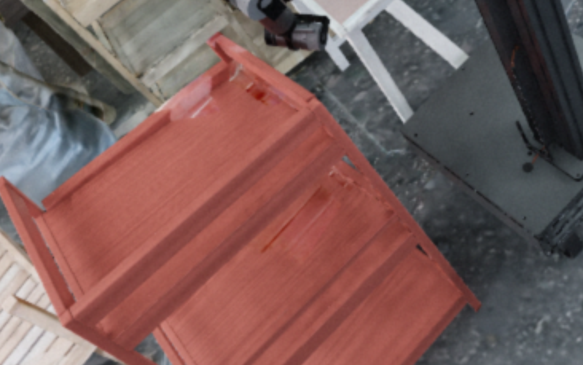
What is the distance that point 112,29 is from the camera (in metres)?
3.007

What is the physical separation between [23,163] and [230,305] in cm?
136.4

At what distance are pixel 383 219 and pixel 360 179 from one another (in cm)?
13.0

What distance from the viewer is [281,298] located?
2.035 m

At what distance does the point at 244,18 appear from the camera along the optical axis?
127.23 inches

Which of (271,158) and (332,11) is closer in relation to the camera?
(271,158)

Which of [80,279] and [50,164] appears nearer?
[80,279]

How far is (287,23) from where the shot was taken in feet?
5.787

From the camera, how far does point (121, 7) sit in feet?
9.994

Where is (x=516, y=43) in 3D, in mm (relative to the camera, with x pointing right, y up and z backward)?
(475, 293, -1730)

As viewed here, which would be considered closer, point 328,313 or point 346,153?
point 346,153

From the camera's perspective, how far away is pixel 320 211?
2116 mm

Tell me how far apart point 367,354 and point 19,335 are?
1171 mm

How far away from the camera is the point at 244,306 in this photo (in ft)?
6.770

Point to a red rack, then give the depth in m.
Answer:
(180,254), 1.671 m

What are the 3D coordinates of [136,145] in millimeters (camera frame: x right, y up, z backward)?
(-343, 81, -1880)

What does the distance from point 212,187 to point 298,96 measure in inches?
9.60

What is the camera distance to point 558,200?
6.563 feet
